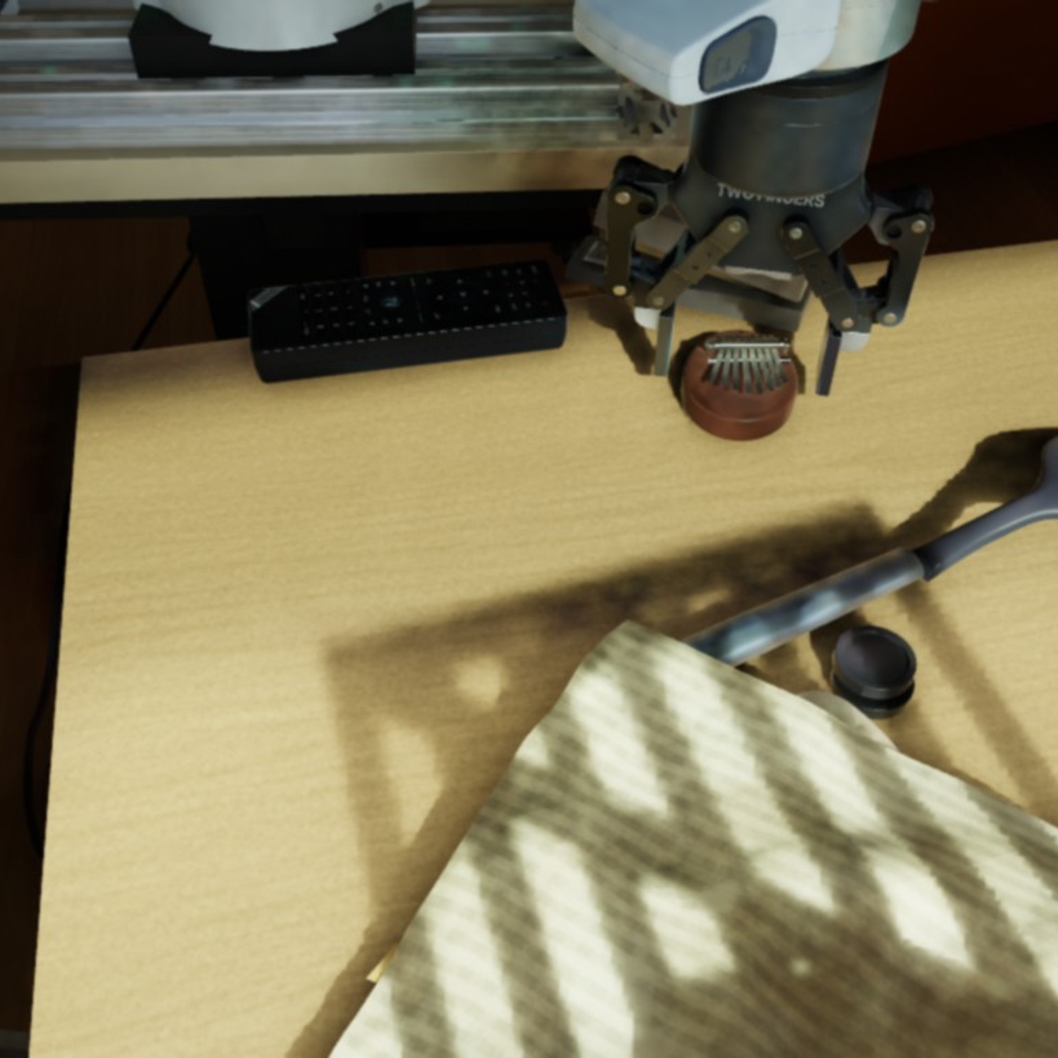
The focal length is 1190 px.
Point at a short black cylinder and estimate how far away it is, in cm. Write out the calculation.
Pixel: (890, 672)
Opposite edges: (834, 649), (914, 675)
Span in pixels = sqrt((914 - 834)**2 + (675 - 649)**2) = 84 px
True span ~ 3.2 cm
Depth = focal length * true span / span in pixels = 1190 * 3.2 / 84 = 45.3 cm
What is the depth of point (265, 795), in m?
0.441
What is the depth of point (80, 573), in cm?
51.5
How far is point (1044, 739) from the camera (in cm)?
46.1
